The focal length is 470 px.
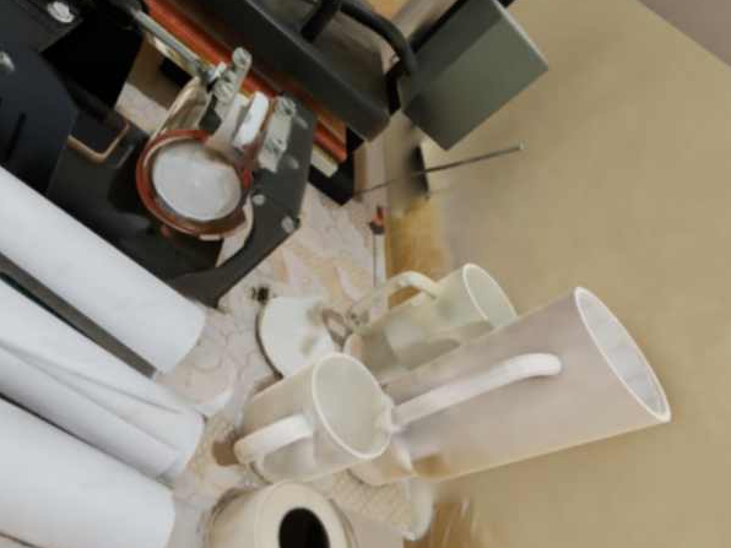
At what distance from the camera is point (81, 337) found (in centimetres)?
26.6

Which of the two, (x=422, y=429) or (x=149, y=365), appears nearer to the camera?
(x=149, y=365)

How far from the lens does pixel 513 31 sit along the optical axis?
1.794ft

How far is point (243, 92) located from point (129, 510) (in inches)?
16.84

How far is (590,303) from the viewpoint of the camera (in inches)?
15.90

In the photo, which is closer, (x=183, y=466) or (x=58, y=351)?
(x=58, y=351)

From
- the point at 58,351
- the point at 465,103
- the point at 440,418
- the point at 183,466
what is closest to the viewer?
the point at 58,351

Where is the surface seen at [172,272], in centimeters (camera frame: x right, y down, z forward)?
(-17.9, -0.2, 39.6)

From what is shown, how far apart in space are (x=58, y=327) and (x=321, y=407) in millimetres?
238

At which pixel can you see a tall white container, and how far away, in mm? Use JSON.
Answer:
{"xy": [450, 429], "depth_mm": 384}

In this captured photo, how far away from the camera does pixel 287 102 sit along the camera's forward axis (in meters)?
0.405

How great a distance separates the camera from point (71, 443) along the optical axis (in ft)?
0.752

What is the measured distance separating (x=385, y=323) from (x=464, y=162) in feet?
0.819

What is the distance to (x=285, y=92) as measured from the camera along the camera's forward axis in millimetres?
454

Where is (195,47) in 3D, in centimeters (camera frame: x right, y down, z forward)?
(-18.3, -23.6, 46.7)

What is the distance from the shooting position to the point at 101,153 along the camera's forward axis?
1.271 ft

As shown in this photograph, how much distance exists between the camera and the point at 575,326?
13.60 inches

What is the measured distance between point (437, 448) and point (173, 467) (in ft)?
0.682
